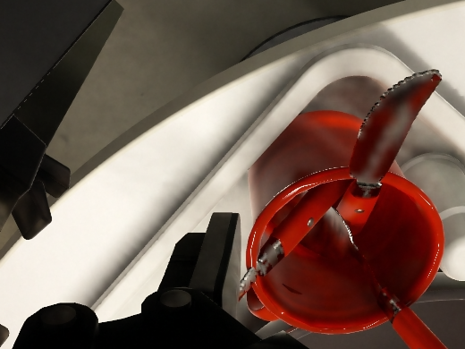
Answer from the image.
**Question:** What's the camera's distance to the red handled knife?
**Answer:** 19.2 cm.

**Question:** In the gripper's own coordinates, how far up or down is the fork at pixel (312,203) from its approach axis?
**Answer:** 5.3 cm down.

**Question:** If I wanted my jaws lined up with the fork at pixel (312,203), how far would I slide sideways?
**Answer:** 2.1 cm left.

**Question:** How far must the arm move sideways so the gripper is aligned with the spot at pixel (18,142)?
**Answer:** 13.4 cm left.

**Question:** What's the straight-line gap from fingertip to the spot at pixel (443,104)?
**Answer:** 16.8 cm.

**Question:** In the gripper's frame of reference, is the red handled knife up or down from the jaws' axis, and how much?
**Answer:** 2.7 cm up.

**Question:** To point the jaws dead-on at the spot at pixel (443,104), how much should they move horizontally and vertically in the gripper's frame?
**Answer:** 4.4 cm right and 1.1 cm down.

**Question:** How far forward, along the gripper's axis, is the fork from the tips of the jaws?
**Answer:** 13.4 cm.

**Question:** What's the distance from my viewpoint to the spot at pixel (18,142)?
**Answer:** 24.9 cm.

